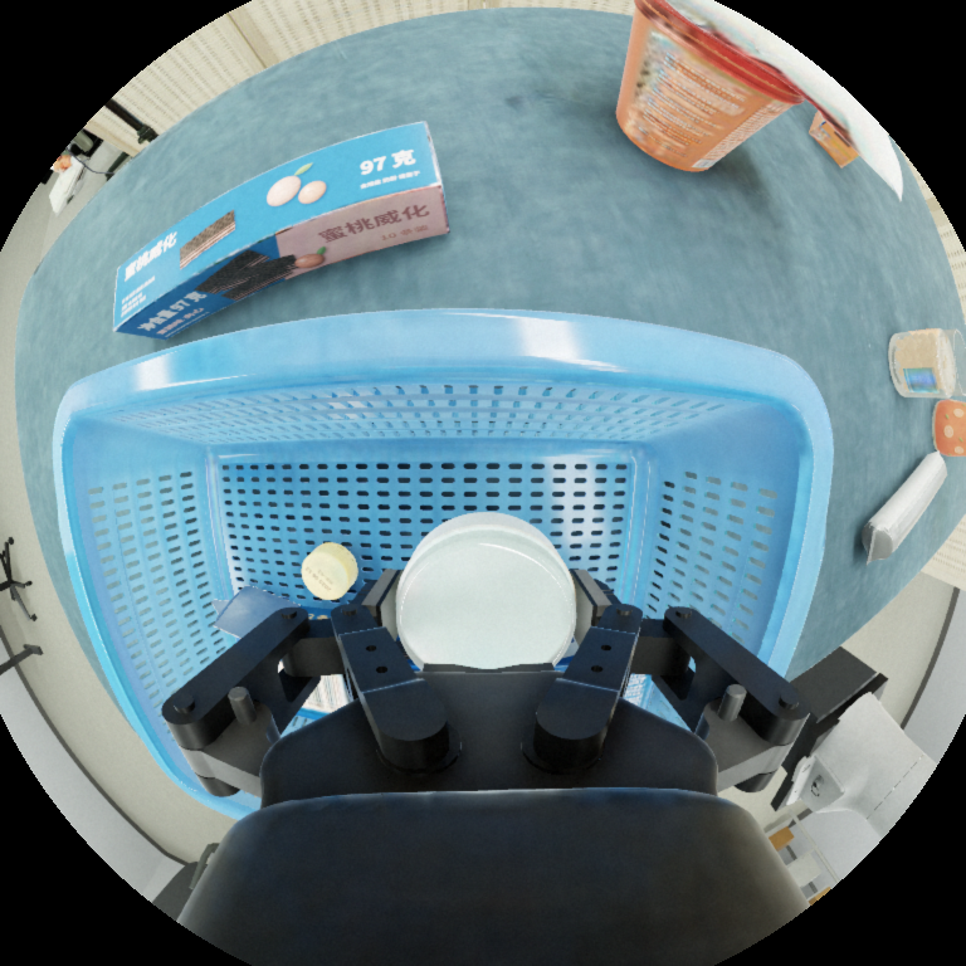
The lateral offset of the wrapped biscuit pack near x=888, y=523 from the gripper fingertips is 35.6 centimetres right.
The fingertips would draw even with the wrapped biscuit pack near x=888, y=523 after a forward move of 3.3 centimetres.
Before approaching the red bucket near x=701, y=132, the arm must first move 13.0 centimetres right and 25.7 centimetres up.
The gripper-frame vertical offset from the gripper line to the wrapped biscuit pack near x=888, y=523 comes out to 0.5 centimetres up.
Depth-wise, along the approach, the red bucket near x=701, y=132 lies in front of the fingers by 0.6 centimetres.
